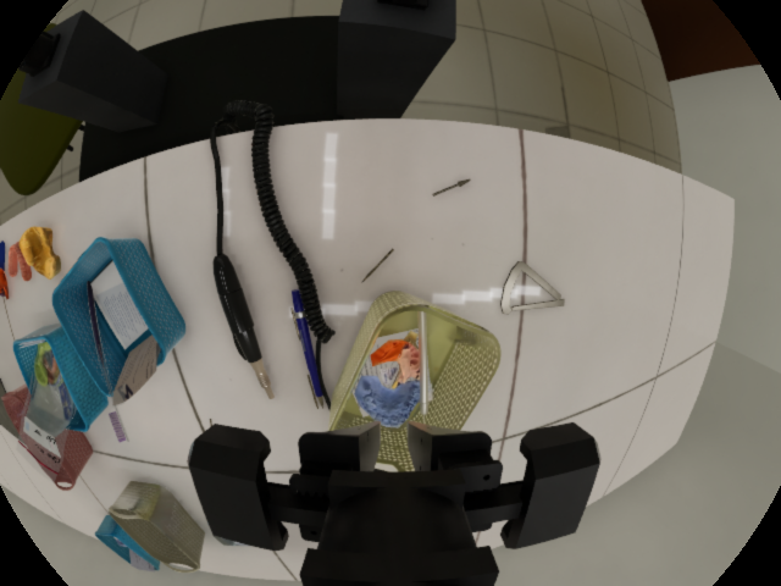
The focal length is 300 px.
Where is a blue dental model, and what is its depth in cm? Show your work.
Position in the image: (392, 404)
Edge pixels: (357, 399), (416, 404)
Span in pixels = √((416 − 357)² + (404 − 399)²) = 59 px
True span ≈ 6.6 cm
Depth = focal length × true span / span in pixels = 300 × 6.6 / 59 = 33.6 cm
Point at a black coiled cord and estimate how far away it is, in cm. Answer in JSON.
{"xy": [294, 258], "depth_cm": 28.5}
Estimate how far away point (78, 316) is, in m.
0.228
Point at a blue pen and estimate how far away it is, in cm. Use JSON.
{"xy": [299, 314], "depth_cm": 30.3}
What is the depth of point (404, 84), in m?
0.415
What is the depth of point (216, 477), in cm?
9.2
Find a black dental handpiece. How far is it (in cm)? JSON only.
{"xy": [222, 272], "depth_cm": 26.6}
